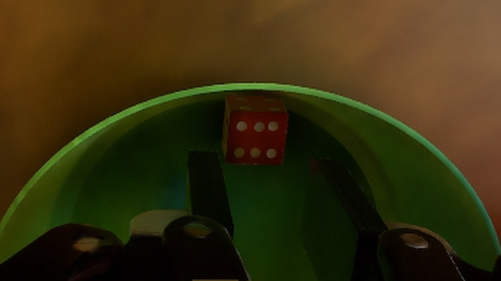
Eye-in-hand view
What's the grasp width for the red die, in millimeters? Answer in JSON.
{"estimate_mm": 17}
